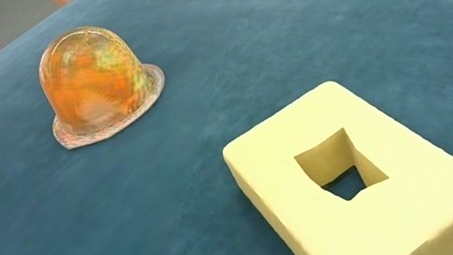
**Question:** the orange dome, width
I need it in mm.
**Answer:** 87 millimeters

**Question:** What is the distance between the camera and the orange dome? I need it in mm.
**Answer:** 338 millimeters

